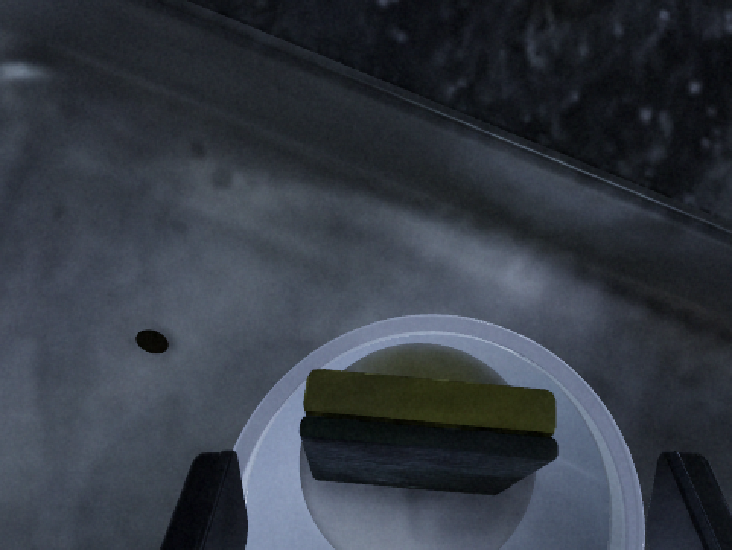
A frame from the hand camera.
- Checking: how far is the sponge near (361, 430) from my camera right now? A rough figure will do. Say it as you would aloud.
- nineteen centimetres
- Range to the spot at pixel (291, 192)? A rough figure will do. Say it as you would aloud.
- twenty-seven centimetres
- Which is further into the scene, the spot at pixel (601, 162) or the spot at pixel (521, 203)?
- the spot at pixel (521, 203)
- Which of the spot at pixel (108, 128) and the spot at pixel (279, 118) is at the greater distance from the camera?
- the spot at pixel (108, 128)
- checking depth order, the spot at pixel (330, 463) or the spot at pixel (667, 477) nearer the camera?
- the spot at pixel (667, 477)
